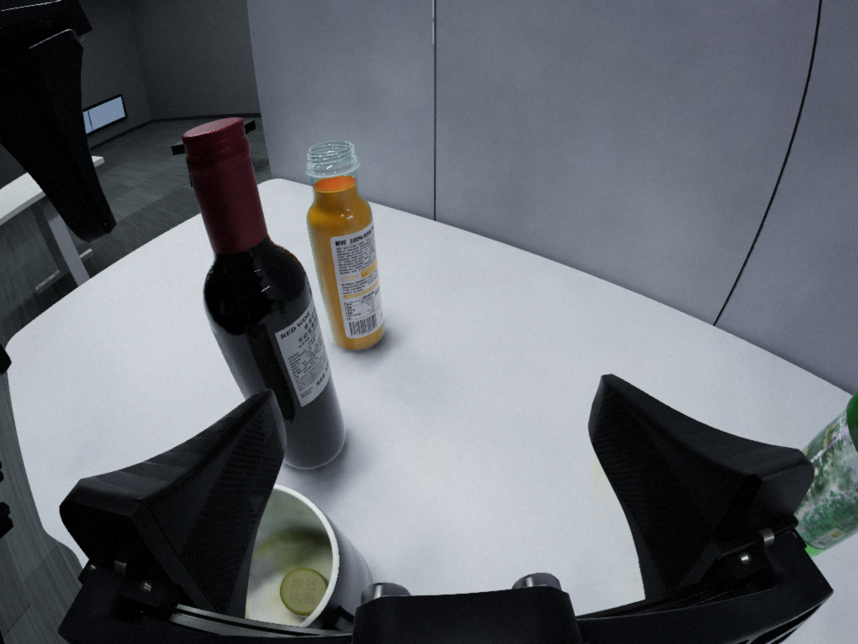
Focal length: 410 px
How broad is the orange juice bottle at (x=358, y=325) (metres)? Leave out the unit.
0.052
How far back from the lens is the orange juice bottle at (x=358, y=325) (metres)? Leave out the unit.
0.355
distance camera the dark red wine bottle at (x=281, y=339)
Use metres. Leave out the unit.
0.198
